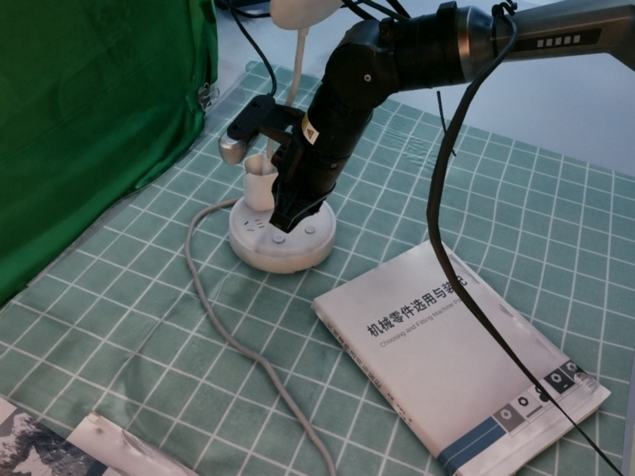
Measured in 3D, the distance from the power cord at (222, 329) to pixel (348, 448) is 18.4 centimeters.
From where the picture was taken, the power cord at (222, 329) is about 63.8 centimeters away.
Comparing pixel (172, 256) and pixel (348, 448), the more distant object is pixel (172, 256).
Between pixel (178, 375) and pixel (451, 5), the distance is 42.7 centimeters.
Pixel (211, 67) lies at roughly 90.2 centimeters from the camera.
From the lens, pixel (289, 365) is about 61.9 centimeters away.
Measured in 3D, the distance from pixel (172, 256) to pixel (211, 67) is 34.0 centimeters.
